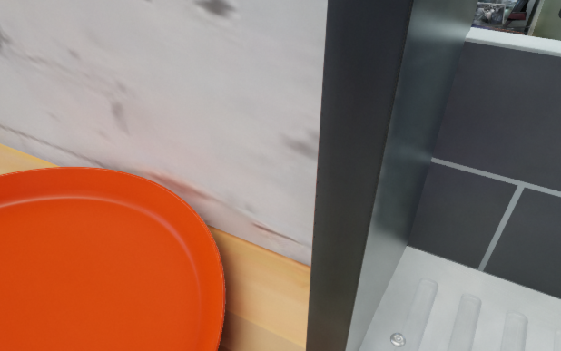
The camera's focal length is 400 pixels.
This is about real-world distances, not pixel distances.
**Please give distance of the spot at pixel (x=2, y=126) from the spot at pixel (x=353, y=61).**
Roughly 26.2 cm in a straight line.

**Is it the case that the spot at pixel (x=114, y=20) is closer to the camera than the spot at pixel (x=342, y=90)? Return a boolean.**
false

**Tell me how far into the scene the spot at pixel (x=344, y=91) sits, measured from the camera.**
Maybe 7.2 cm.

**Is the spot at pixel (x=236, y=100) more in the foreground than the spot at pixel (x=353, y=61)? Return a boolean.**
false

